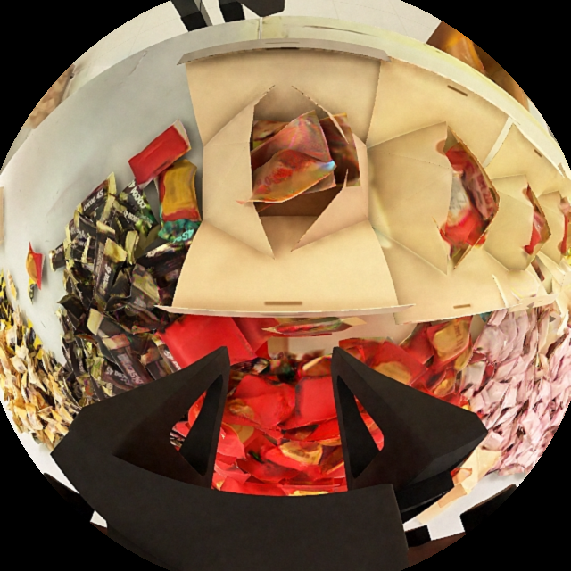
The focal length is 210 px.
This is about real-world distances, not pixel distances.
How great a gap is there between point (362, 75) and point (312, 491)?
12.26 inches

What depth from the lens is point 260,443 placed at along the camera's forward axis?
0.487 feet

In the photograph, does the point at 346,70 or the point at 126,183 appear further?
the point at 126,183

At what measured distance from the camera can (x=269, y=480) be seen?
136mm

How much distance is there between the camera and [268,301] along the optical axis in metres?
0.11

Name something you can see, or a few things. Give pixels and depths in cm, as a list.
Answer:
- beige box (313, 278): 11.7 cm
- small red packet (147, 159): 12.8 cm

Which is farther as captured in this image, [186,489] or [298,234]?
[298,234]

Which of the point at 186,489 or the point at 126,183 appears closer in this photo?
the point at 186,489

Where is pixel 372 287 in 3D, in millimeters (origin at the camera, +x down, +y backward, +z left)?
(1, -113, -49)

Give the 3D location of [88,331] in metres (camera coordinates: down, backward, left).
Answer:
(0.040, -0.126, 0.172)

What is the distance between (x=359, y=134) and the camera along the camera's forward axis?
0.12 metres

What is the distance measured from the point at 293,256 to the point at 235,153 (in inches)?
2.82

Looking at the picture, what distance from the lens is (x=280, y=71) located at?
0.09 metres

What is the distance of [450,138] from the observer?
0.348 feet

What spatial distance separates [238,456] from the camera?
0.396 ft

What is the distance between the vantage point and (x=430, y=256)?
0.13 metres

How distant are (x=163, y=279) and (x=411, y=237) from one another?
0.19 meters

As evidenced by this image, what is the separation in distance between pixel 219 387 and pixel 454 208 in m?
0.19
